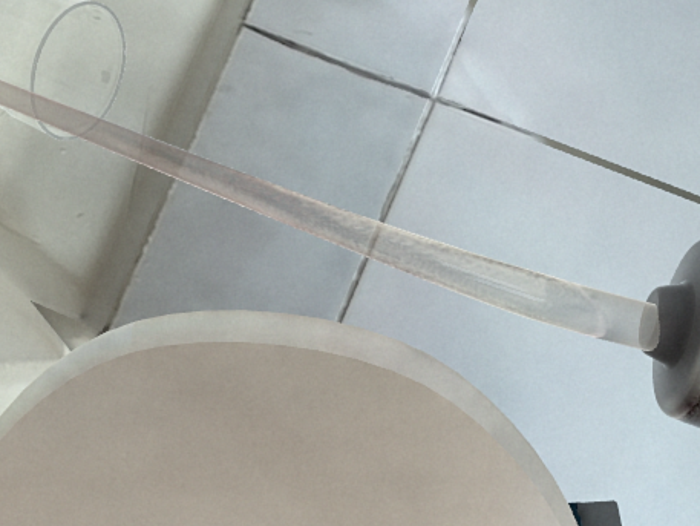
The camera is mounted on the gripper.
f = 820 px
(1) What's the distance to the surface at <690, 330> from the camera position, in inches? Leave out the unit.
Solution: 6.3
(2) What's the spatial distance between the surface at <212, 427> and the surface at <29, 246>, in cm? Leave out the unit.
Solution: 48.2
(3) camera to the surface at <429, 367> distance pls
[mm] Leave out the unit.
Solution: 91
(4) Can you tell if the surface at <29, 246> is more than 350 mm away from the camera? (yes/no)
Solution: yes
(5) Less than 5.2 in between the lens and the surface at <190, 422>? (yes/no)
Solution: yes
